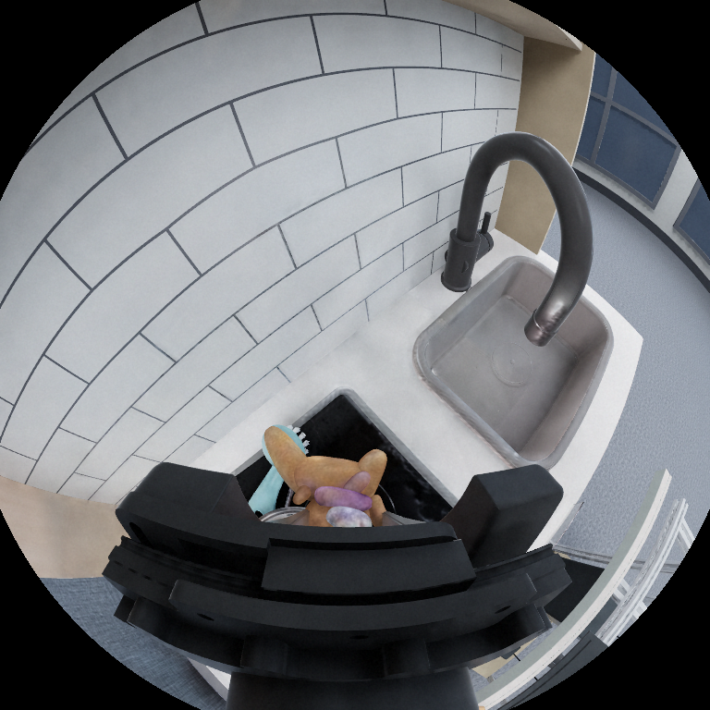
The orange brown stuffed bunny located at (341, 503) and pixel (195, 267) are 5.8 inches apart.
The photo places the tap spout located at (548, 157) at a depth of 3.4 inches.
The camera is separated from pixel (324, 509) by 4.9 inches.
The nearer to the camera, of the orange brown stuffed bunny located at (341, 503) and pixel (473, 118), is the orange brown stuffed bunny located at (341, 503).
Pixel (62, 290) lies at roughly 2.6 inches from the camera.
Between pixel (221, 224) and pixel (202, 404), the more distant from the lens is pixel (202, 404).
Along the camera's viewing axis, pixel (219, 91) is 2.4 inches out.
Pixel (195, 267) is at a depth of 4.6 inches.
